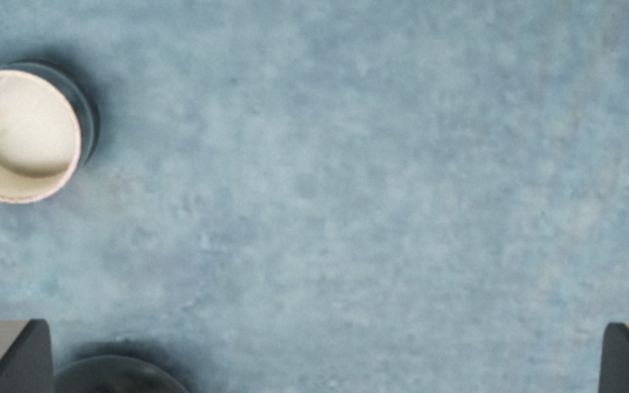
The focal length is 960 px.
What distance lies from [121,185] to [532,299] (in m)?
0.201

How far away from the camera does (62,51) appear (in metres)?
0.426

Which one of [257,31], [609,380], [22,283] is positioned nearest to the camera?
[609,380]

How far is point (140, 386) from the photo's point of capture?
43.1cm

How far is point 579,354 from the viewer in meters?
0.464

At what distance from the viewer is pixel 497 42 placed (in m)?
0.425

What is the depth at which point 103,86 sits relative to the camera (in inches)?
16.92

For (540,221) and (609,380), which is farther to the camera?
(540,221)

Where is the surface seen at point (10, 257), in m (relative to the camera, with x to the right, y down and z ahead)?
(-0.143, 0.029, 0.450)

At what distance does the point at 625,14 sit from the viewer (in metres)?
0.422

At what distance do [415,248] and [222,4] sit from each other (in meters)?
0.143

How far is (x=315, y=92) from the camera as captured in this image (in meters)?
0.430

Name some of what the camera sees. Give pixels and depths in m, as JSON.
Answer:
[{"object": "small black cup", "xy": [47, 111], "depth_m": 0.428}]

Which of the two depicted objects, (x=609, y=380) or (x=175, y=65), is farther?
(x=175, y=65)

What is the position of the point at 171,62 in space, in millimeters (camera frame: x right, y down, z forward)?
(-64, -60, 427)

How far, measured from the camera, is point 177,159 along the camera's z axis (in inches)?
17.26

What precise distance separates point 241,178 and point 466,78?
0.112 m

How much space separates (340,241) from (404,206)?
3.4cm
